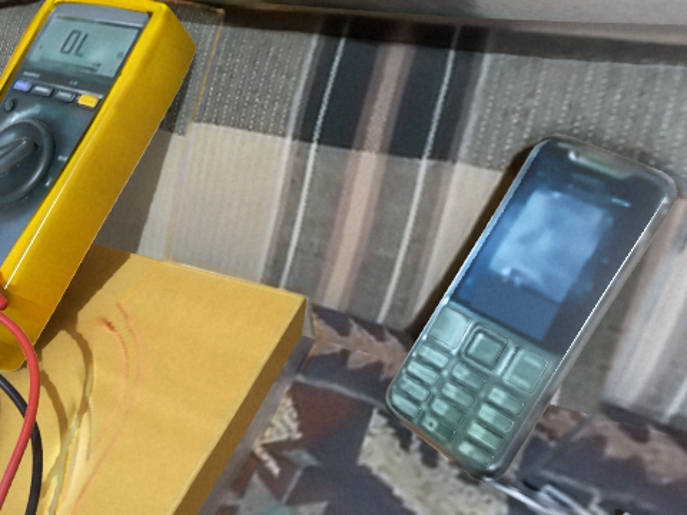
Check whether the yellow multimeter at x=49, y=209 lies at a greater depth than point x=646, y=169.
Yes

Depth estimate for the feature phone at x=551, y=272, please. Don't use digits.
Two hundred millimetres

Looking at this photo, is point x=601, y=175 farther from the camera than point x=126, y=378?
No

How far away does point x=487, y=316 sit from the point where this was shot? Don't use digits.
Two hundred six millimetres

